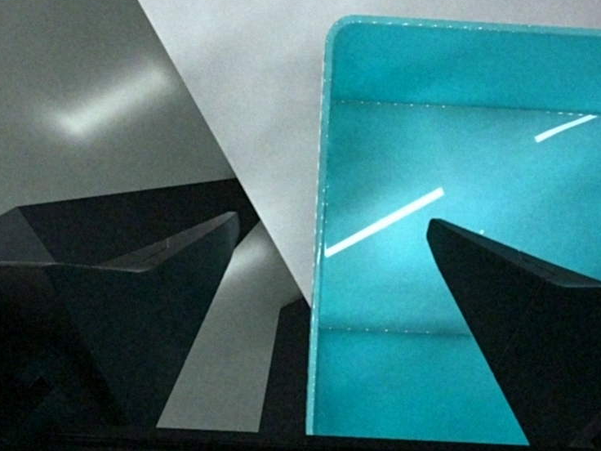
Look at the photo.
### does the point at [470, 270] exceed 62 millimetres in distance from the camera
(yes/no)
yes

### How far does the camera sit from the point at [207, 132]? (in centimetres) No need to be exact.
82 centimetres

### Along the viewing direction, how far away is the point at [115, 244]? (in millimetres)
234 millimetres

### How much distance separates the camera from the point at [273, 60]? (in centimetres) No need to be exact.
19 centimetres

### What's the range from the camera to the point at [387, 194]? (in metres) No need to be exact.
0.21 metres

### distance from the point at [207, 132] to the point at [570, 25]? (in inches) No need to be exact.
34 inches

